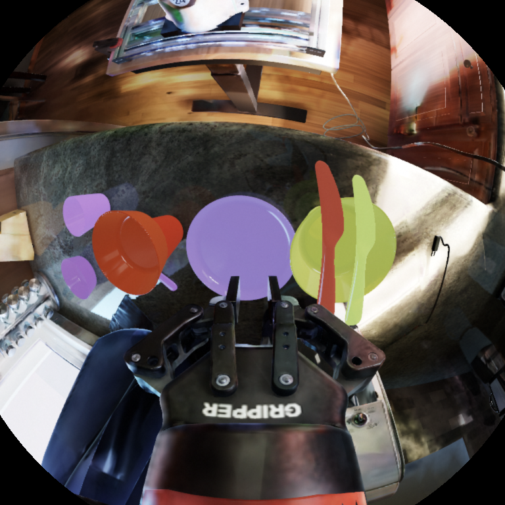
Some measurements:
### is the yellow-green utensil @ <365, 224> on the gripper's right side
Yes.

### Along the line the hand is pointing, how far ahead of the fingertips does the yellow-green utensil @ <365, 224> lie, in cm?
The yellow-green utensil @ <365, 224>: 2.7 cm.

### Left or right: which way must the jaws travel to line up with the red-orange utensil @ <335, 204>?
Pretty sure it's right.

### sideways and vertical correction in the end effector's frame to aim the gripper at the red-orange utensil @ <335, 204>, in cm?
The sideways and vertical offset from the gripper's axis to the red-orange utensil @ <335, 204> is 7.5 cm to the right and 6.5 cm up.

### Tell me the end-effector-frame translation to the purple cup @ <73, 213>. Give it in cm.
Roughly 35.7 cm to the left, 5.0 cm up and 15.8 cm forward.

